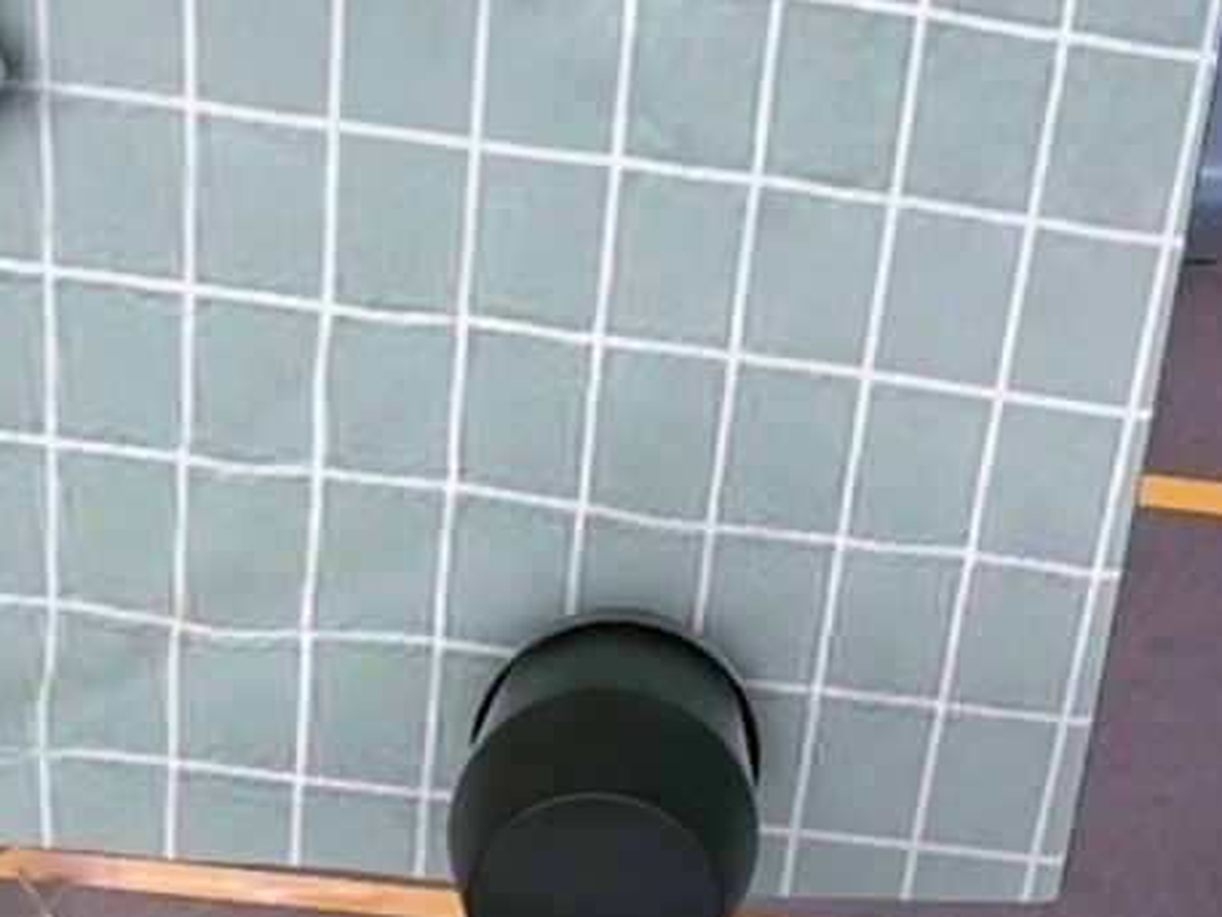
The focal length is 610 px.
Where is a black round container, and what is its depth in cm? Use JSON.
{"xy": [664, 816], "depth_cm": 11.6}
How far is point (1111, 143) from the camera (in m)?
0.17
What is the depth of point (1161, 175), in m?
0.17
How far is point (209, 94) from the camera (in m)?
0.17
